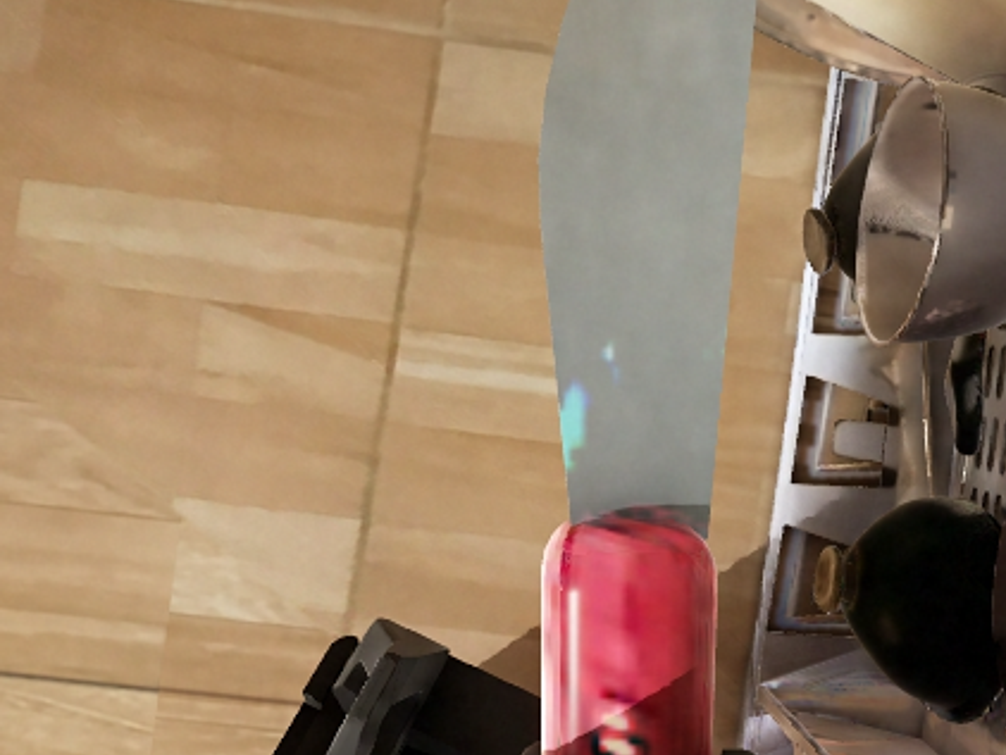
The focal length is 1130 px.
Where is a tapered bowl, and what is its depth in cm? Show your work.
Position in the image: (992, 251)
Endpoints: (937, 340), (992, 93)
Size in pixels = √((992 − 937)² + (340 − 93)²) = 253 px
Actual size ≈ 10.0 cm
Depth = focal length × actual size ÷ size in pixels = 1130 × 10.0 ÷ 253 = 44.7 cm
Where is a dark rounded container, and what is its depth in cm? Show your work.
Position in the image: (938, 653)
Endpoints: (866, 652), (996, 528)
Size in pixels = √((996 − 866)² + (652 − 528)²) = 180 px
Actual size ≈ 9.3 cm
Depth = focal length × actual size ÷ size in pixels = 1130 × 9.3 ÷ 180 = 58.4 cm
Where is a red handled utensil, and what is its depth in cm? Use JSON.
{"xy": [640, 558], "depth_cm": 9.4}
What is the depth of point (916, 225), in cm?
53.4
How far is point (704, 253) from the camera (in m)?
0.095
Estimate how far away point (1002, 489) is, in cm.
60.7
